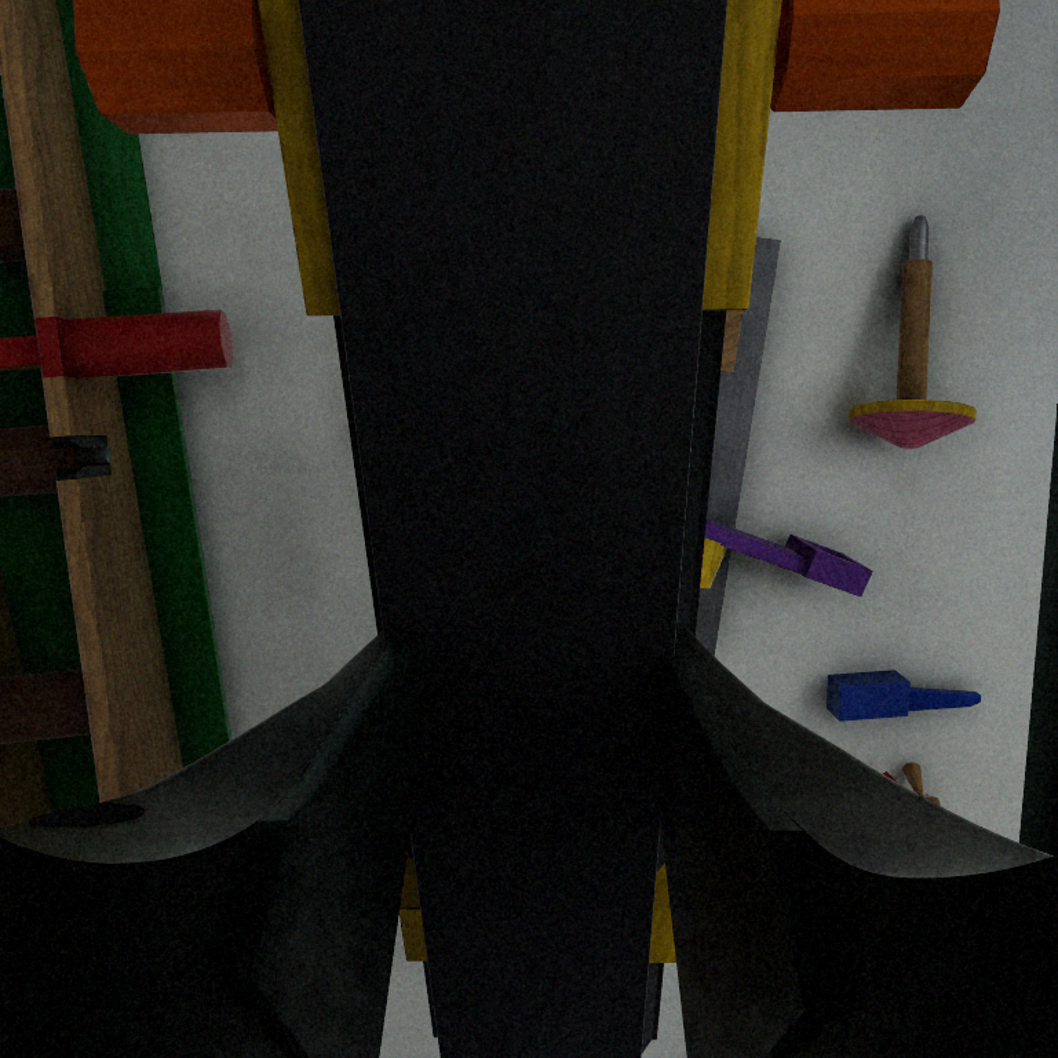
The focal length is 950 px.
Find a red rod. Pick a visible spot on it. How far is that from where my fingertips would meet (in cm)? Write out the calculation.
Where the fingertips would meet: pixel (532, 590), depth ≈ 13.9 cm
Red rod: pixel (138, 351), depth ≈ 26.1 cm
Ahead = object depth - fingertip depth = 26.1 - 13.9 = 12.2 cm
Right of the fingertips ≈ -10.8 cm
Down from the fingertips ≈ -5.8 cm
Distance = √(ahead² + right² + down²) = √(12.2² + (-10.8)² + (-5.8)²) = 17.3 cm
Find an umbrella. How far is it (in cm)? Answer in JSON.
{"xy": [887, 420], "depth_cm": 30.8}
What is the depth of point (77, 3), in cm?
10.2
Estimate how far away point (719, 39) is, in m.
0.085
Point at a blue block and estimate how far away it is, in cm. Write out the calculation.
Location: (864, 686)
Edges: (901, 675), (904, 716)
Size in the image = √((904 - 901)² + (716 - 675)²) = 41 px
Real size ≈ 1.5 cm
Depth = focal length · real size / size in the image = 950 · 1.5 / 41 = 34.8 cm
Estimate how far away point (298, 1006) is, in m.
0.074
